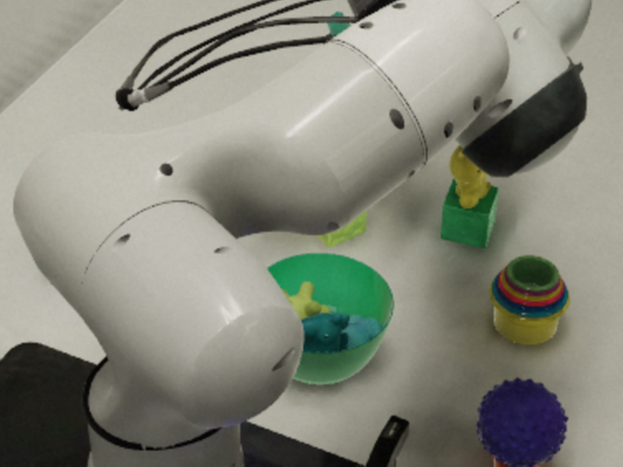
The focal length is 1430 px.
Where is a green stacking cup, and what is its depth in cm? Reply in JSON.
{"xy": [532, 265], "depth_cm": 154.8}
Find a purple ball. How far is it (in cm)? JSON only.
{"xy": [517, 438], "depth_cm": 133.2}
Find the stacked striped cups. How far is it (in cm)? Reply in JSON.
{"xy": [542, 332], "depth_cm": 153.4}
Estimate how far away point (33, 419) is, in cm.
134.9
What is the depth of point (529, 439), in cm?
132.9
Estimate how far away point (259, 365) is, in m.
0.860
